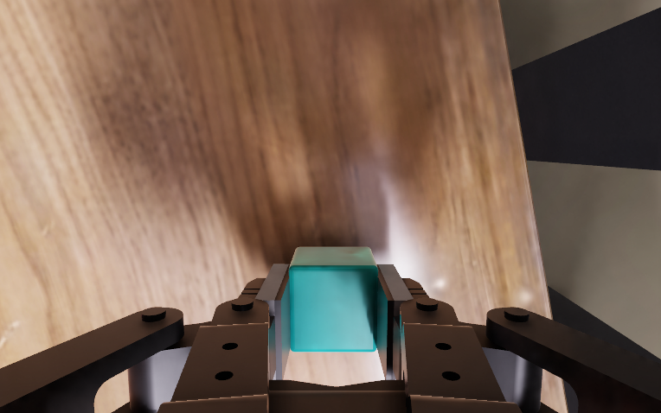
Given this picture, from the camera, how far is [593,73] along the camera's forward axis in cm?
46.0

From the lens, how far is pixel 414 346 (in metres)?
0.069

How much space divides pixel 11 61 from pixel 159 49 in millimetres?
52

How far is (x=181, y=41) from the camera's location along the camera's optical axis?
0.489ft

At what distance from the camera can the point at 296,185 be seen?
0.156 metres

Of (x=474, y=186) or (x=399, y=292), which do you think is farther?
(x=474, y=186)

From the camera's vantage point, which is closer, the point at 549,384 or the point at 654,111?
the point at 549,384

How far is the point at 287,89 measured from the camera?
0.151 meters

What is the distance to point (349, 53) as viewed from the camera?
149 millimetres

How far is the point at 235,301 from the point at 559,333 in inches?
2.68

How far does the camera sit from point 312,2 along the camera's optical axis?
5.79 inches

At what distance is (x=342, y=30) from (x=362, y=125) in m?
0.033

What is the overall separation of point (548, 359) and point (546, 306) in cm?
9.3

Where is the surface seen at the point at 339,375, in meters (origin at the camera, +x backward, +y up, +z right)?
(-0.166, -0.065, 0.003)

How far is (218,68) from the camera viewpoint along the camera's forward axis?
15.0 centimetres

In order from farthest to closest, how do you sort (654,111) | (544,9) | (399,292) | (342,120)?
(544,9)
(654,111)
(342,120)
(399,292)

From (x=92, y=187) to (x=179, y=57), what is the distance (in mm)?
57

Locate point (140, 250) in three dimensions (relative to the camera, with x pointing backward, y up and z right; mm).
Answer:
(-160, -17, -70)

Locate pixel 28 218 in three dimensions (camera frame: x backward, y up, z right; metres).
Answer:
(-0.158, -0.004, -0.111)

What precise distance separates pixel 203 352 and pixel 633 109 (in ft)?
1.575

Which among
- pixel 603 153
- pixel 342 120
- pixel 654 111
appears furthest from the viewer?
pixel 603 153

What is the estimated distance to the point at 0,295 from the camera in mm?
162

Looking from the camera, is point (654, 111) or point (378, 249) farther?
point (654, 111)
